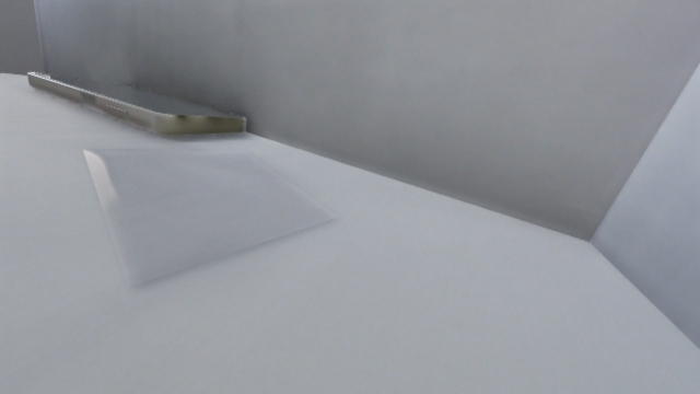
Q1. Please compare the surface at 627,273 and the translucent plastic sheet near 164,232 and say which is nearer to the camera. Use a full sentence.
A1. Looking at the surface at 627,273 and the translucent plastic sheet near 164,232, what sits nearer the lens is the translucent plastic sheet near 164,232.

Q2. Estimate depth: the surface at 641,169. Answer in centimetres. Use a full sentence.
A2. The surface at 641,169 has a depth from the camera of 14.7 cm.

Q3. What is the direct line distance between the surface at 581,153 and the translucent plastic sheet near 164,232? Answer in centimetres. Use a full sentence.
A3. Measured point to point, the surface at 581,153 and the translucent plastic sheet near 164,232 are 21.0 cm apart.

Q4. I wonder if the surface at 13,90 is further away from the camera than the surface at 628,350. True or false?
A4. true

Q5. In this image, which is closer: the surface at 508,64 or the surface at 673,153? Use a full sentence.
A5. The surface at 508,64 and the surface at 673,153 differ in depth, and the closer of them is the surface at 673,153.

